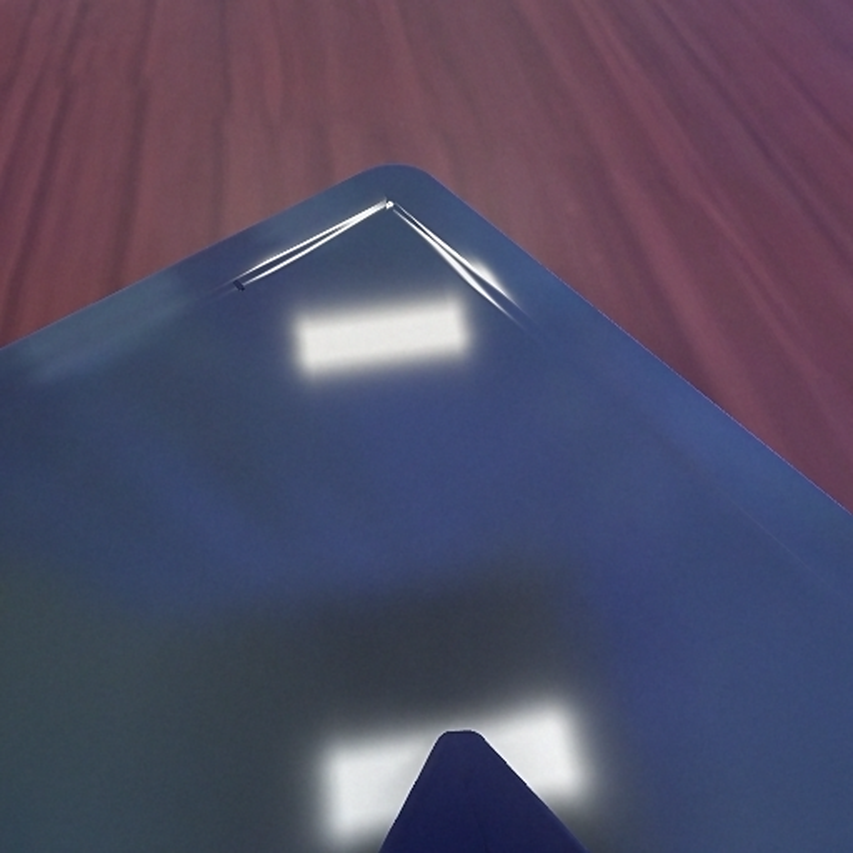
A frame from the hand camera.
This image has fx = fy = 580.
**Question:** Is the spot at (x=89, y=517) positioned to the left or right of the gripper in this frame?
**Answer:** Left

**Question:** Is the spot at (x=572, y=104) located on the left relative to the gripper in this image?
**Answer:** No

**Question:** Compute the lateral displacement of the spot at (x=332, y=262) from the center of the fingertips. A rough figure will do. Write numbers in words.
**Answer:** Left two centimetres

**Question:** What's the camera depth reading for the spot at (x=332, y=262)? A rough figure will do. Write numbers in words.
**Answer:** Twelve centimetres

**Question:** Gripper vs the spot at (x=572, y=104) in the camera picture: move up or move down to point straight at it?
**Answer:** Up

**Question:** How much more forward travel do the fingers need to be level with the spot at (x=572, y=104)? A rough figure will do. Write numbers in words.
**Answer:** Seventeen centimetres

